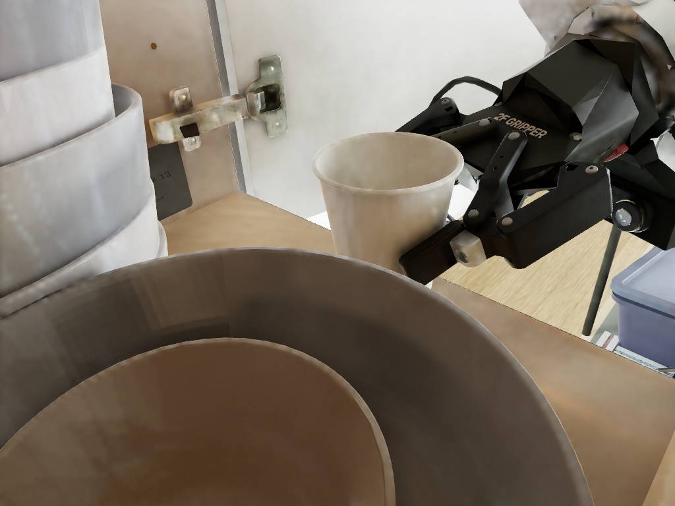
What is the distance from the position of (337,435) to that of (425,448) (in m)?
0.040

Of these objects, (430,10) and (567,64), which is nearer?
(567,64)

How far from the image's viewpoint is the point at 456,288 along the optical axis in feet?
1.079

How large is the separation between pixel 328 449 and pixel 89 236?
0.117 meters

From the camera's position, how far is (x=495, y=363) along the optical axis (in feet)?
0.475

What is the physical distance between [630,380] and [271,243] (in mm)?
245

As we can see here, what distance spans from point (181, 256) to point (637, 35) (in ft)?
0.863

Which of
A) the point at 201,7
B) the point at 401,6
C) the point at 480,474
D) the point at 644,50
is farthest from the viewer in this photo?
the point at 401,6

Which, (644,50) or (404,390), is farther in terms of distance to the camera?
(644,50)

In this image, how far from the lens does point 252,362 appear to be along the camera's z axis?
17.1 cm

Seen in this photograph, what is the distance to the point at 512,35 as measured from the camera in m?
0.563

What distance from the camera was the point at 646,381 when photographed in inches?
10.17

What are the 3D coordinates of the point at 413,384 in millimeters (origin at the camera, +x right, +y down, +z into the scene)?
(27, 47, 183)

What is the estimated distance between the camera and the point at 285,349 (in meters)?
0.165

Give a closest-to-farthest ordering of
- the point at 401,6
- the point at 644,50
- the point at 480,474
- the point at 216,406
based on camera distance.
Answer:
the point at 480,474, the point at 216,406, the point at 644,50, the point at 401,6

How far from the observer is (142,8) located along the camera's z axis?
1.133 feet

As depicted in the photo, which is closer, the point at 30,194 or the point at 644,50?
the point at 30,194

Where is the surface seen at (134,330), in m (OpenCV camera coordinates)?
(-0.078, 0.030, 0.198)

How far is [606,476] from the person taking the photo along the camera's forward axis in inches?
8.57

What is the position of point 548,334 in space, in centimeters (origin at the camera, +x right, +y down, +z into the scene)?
(11.9, 4.6, 29.0)

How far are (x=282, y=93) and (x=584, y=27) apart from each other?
9.14 inches

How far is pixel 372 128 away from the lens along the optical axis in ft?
1.671

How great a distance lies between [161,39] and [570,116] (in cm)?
27.5
